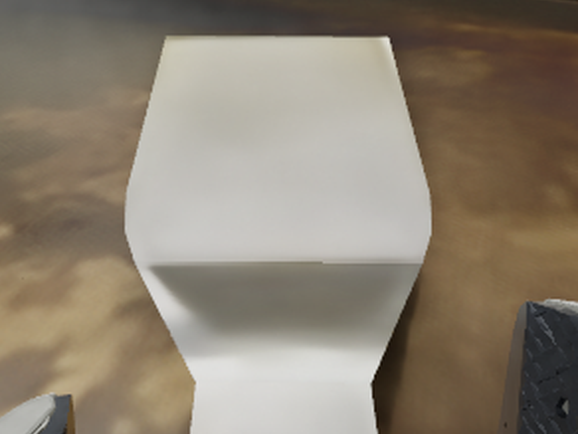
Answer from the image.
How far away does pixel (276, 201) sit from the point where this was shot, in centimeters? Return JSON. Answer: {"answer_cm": 15.8}
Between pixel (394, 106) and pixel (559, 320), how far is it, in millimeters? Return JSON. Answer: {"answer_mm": 147}
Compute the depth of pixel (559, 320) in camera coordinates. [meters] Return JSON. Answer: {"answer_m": 0.059}
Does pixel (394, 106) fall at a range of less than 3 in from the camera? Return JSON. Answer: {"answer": false}
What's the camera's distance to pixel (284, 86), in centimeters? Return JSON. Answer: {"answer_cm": 20.3}
